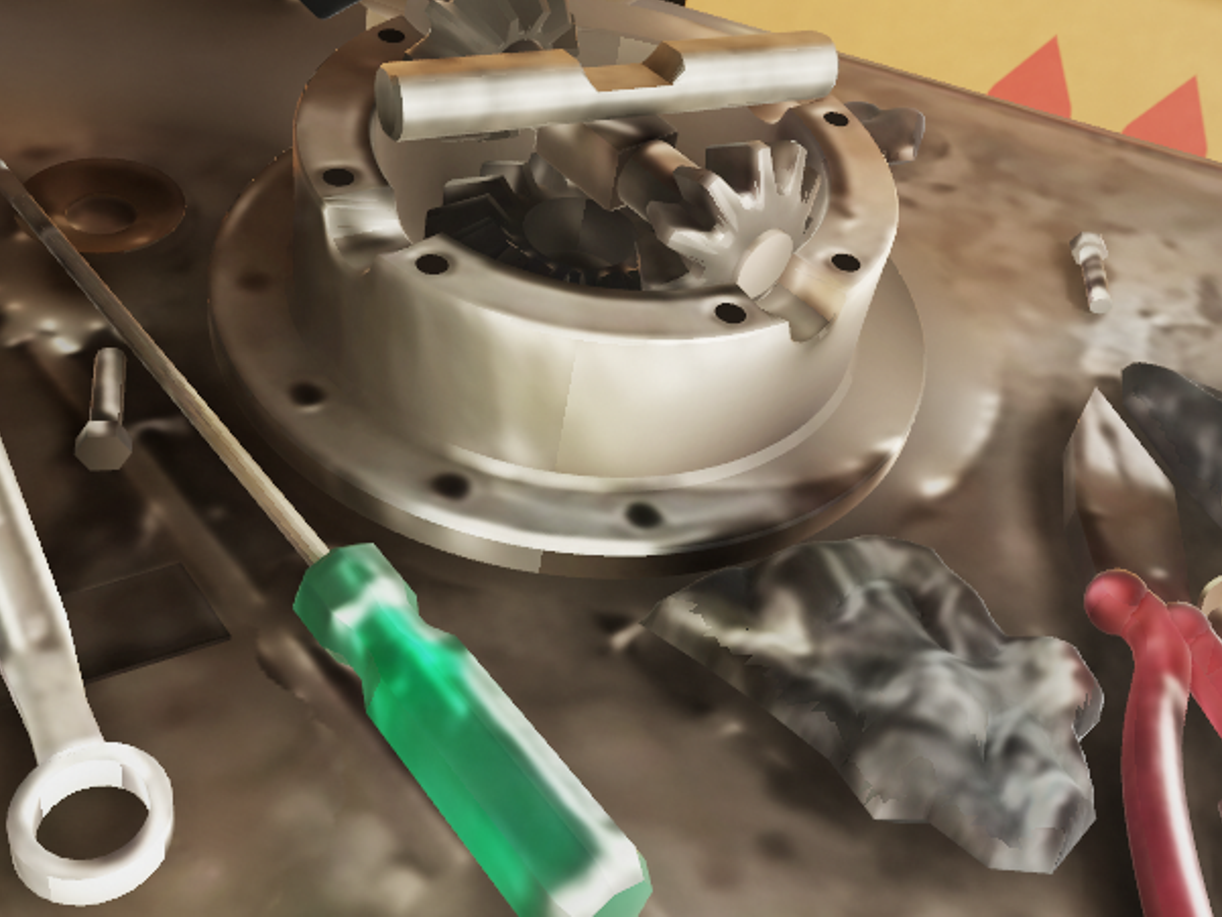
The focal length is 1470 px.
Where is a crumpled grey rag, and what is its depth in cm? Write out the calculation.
Pixel: (893, 724)
Opposite edges: (760, 561), (1090, 825)
Apparent size = sqrt((1090 - 760)^2 + (825 - 561)^2) = 423 px
Physical size: about 9.7 cm
Distance = focal length * physical size / apparent size = 1470 * 9.7 / 423 = 33.7 cm
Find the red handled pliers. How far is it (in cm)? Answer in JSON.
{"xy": [1159, 613], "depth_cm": 39.0}
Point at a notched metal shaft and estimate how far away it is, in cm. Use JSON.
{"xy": [810, 70], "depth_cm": 41.3}
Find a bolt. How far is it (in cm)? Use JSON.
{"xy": [92, 450], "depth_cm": 37.2}
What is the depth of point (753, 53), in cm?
40.5
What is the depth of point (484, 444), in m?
0.373
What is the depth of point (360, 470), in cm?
36.7
